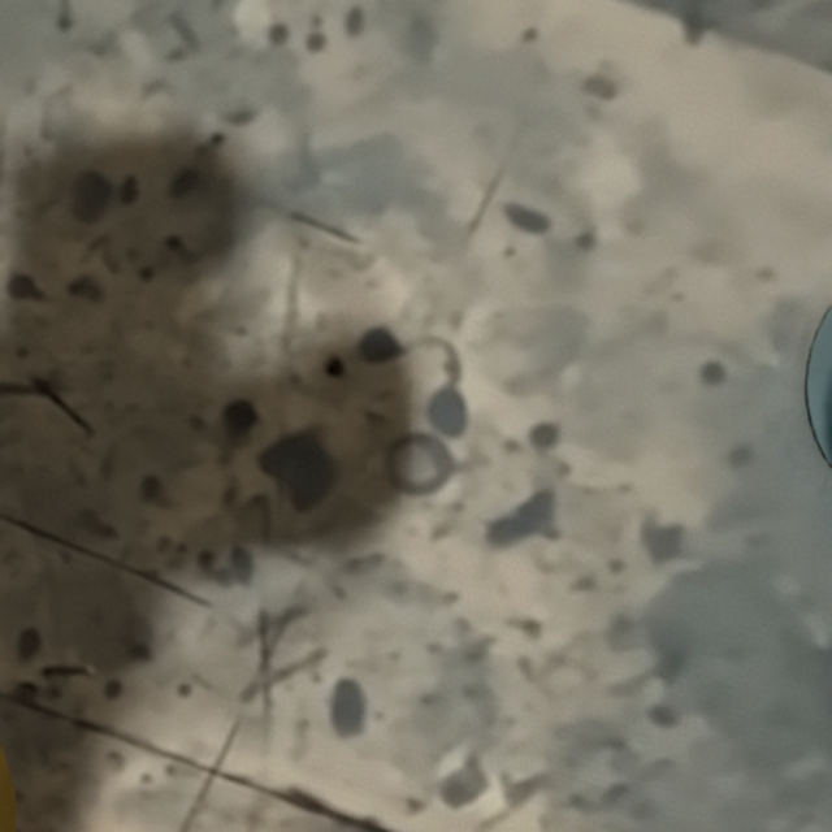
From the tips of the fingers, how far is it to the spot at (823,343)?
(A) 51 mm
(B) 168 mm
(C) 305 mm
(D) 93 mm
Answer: (C)
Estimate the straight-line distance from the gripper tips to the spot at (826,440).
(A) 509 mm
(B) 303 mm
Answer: (B)
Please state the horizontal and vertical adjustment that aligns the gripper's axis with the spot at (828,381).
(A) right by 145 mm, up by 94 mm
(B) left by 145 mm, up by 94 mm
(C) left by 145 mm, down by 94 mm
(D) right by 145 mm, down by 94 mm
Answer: (D)
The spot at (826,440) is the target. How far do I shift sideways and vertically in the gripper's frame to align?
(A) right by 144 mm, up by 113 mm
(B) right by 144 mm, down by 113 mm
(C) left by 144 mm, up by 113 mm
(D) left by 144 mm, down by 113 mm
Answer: (B)
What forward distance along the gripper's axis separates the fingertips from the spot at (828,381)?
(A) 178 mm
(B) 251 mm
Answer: (B)
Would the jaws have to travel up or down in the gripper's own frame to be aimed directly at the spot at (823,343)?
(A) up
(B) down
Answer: (B)
